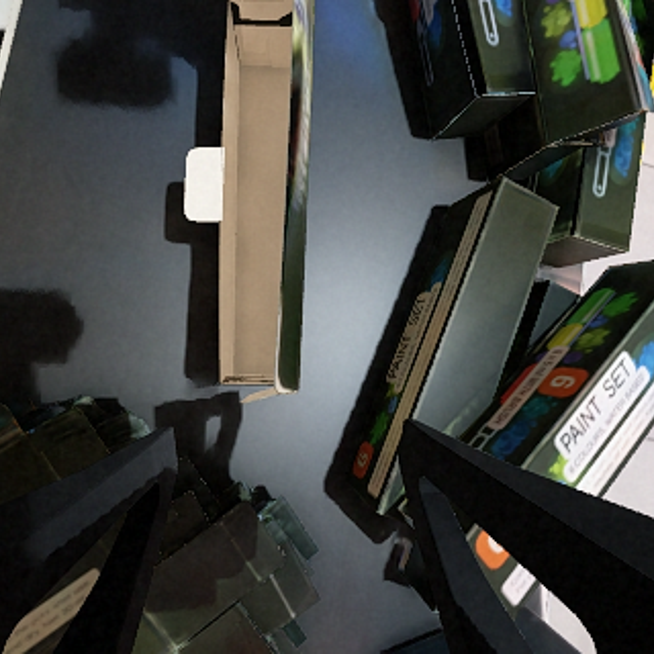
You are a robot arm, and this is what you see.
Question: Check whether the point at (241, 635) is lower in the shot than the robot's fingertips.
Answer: yep

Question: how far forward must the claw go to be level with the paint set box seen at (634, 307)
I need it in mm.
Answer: 78 mm

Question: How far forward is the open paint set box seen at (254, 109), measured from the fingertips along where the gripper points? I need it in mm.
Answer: 153 mm

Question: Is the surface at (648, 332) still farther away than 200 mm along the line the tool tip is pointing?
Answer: nope

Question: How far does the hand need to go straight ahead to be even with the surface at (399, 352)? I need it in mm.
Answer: 106 mm

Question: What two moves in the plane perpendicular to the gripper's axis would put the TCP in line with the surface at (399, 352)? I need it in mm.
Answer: right 63 mm, down 22 mm

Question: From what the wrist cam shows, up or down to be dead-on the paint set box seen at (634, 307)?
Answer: up

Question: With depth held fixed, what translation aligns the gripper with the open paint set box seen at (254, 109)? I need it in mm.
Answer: left 17 mm, up 102 mm

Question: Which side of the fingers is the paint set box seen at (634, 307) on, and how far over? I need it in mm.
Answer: right 156 mm

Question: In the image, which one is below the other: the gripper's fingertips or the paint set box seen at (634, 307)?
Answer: the gripper's fingertips

